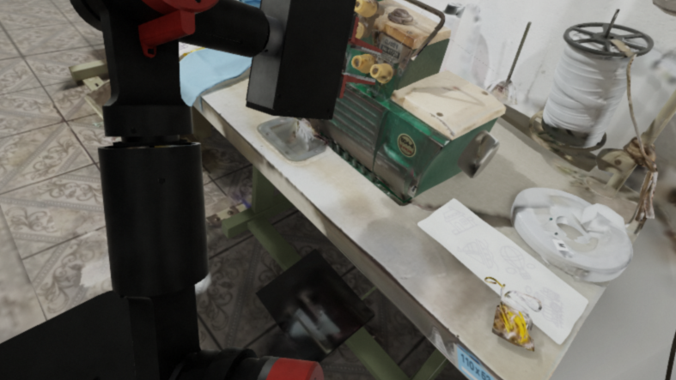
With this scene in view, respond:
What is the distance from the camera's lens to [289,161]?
0.593 m

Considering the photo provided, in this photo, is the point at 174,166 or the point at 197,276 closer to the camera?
the point at 174,166

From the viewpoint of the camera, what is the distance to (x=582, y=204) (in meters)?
0.613

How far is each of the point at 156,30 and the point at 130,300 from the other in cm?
16.6

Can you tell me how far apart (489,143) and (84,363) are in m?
0.878

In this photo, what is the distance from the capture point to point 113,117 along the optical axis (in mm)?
224

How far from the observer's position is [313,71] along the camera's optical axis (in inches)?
15.11

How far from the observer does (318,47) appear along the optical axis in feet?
1.237

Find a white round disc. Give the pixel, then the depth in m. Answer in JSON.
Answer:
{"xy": [594, 255], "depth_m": 0.538}

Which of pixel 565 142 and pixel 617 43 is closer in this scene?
pixel 617 43

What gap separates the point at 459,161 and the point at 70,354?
0.854 meters

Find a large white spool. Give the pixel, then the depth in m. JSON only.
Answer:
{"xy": [589, 93], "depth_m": 0.585}

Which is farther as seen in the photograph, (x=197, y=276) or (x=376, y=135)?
(x=376, y=135)

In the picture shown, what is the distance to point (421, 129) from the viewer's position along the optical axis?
508 millimetres

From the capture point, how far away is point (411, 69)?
1.749 ft

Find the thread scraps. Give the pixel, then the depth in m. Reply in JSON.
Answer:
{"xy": [518, 321], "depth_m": 0.440}

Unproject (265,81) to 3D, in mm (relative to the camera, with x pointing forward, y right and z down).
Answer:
(365, -68, -105)

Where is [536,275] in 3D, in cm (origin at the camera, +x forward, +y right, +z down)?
(51.4, 26.2, 11.1)

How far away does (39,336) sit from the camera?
832mm

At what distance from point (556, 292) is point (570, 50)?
1.195 feet
